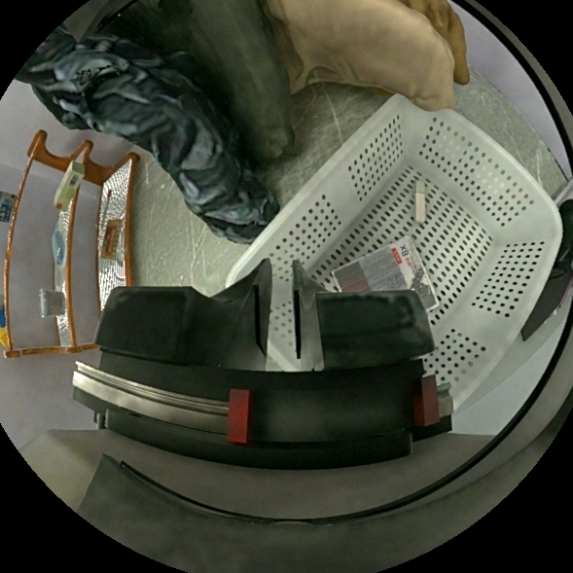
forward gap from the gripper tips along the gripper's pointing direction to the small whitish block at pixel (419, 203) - 128 mm
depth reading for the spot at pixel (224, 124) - 243 mm
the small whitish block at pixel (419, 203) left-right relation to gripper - right
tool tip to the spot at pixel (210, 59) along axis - 180 mm
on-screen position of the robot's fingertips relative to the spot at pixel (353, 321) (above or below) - above
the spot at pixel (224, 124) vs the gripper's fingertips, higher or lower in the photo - higher
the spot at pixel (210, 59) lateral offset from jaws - left: 80 mm
